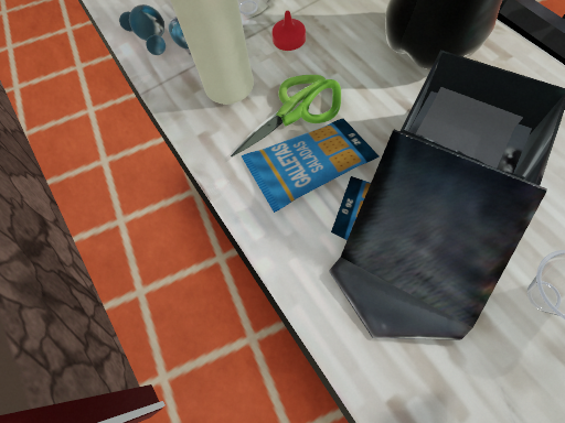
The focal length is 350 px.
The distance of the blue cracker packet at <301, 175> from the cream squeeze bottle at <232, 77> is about 4.7 in.
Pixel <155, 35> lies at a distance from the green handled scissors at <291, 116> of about 7.5 in.
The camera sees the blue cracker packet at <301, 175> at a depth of 12.6 in.
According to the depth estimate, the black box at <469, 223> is 9.9 in from the camera.
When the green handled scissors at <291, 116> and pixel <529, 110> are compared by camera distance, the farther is the green handled scissors at <291, 116>.
